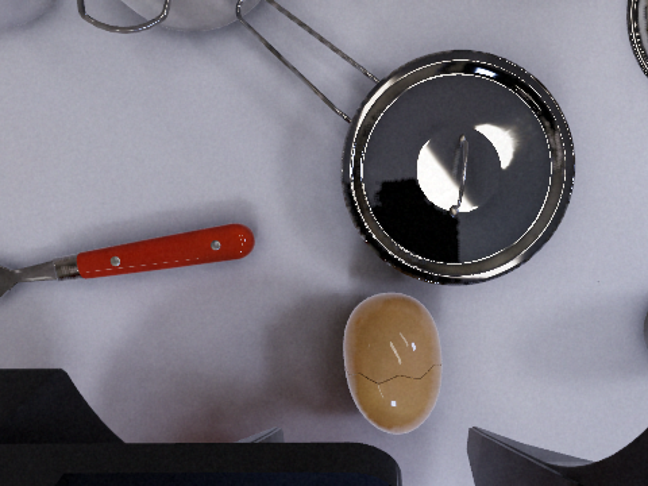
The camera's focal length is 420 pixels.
Question: Please report the left/right offset of the light brown egg at [396, 396] from the gripper. (in inches)
Answer: 0.3 inches to the right

Question: What distance is the fork from the camera at? (in inches)
Answer: about 8.0 inches

Question: Say whether the lid at [442, 131] is less than 2 inches from the pincer tips.
Answer: no

Question: Next target pixel [141, 172]: what gripper-frame move gets the fingertips there? (in inches)
Answer: 4.6 inches to the left, 2.7 inches up, 3.9 inches forward

Question: How do I reposition the tool tip sideways and up or down so it's aimed at pixel [579, 0]? (in inches)
Answer: 3.8 inches to the right, 5.8 inches up

